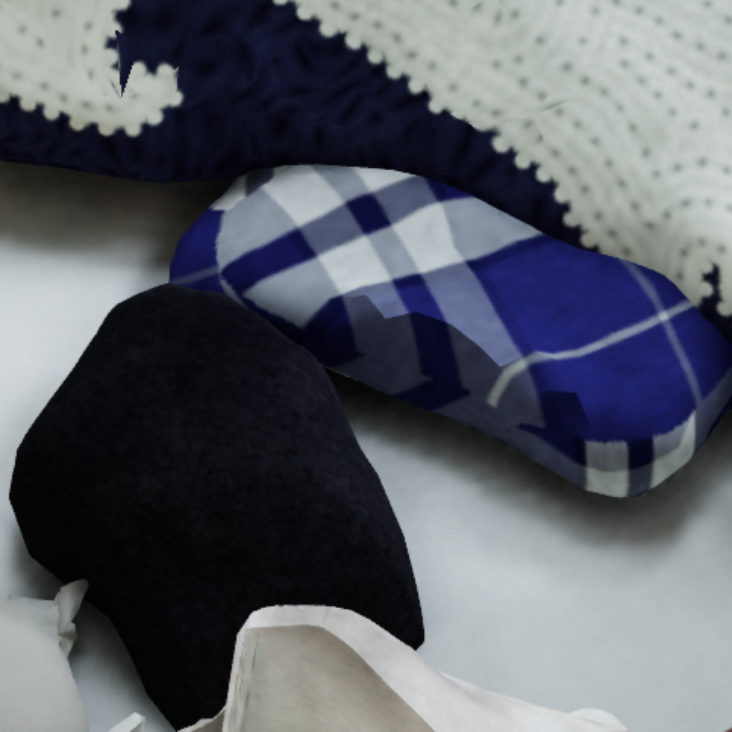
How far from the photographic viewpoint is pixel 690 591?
0.55m

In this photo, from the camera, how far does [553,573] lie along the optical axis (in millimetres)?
549

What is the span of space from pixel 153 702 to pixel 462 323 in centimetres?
10.0

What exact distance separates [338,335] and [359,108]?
49 mm

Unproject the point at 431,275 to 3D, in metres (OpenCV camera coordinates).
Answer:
(0.014, -0.019, 0.547)

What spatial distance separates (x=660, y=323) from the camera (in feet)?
1.78

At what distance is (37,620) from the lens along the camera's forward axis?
52.4cm

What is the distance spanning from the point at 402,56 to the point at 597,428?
0.291 ft

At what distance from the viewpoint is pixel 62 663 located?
0.52 meters

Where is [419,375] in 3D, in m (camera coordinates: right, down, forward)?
(0.011, 0.002, 0.545)

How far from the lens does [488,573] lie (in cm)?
54.8

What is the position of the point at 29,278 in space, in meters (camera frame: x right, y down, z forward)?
(-0.074, -0.019, 0.574)

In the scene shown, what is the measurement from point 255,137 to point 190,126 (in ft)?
0.05

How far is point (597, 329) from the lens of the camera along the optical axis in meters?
0.54

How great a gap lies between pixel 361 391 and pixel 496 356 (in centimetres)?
4.2

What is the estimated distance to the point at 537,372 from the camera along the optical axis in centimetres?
53.3

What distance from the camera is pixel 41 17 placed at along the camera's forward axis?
0.55m
